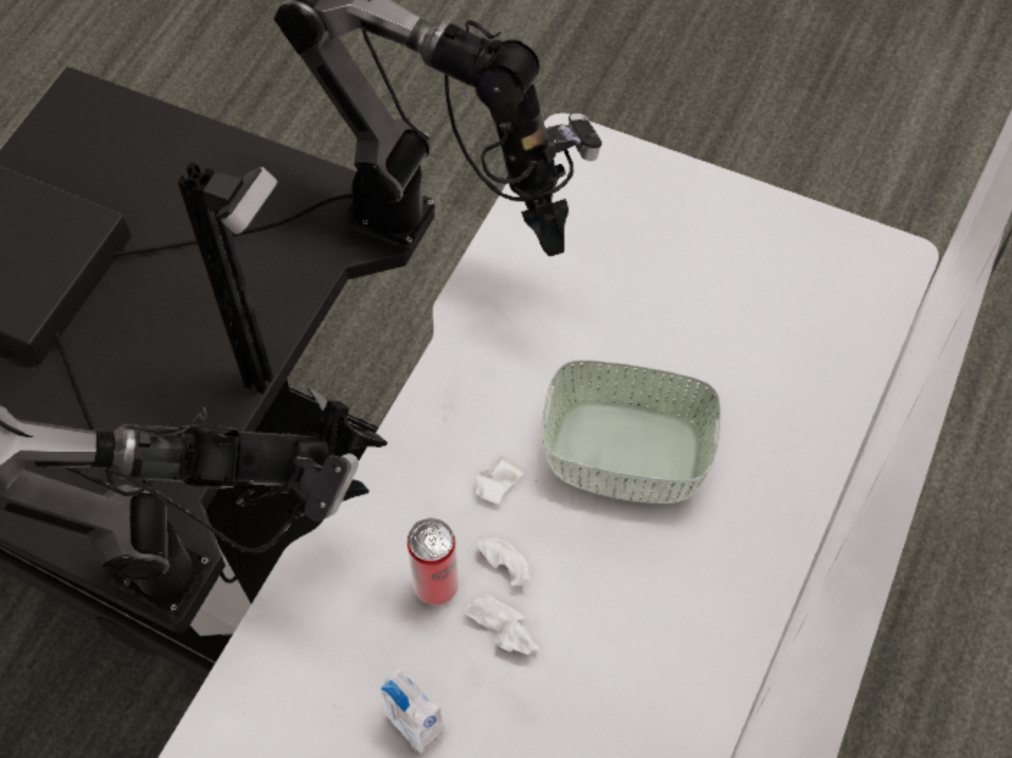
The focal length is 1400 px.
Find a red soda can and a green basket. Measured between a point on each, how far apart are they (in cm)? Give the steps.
Red soda can: pixel (423, 557), depth ≈ 161.4 cm
Green basket: pixel (651, 469), depth ≈ 179.6 cm
Difference across the image ≈ 31.1 cm
Depth difference = 179.6 − 161.4 = 18.2 cm
Straight-line distance = √(difference across the image² + depth difference²) = √(31.1² + 18.2²) = 36.0 cm
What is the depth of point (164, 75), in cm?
322.7
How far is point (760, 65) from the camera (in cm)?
310.0
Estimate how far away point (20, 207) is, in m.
2.01
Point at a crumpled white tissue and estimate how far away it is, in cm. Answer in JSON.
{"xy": [493, 551], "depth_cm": 173.7}
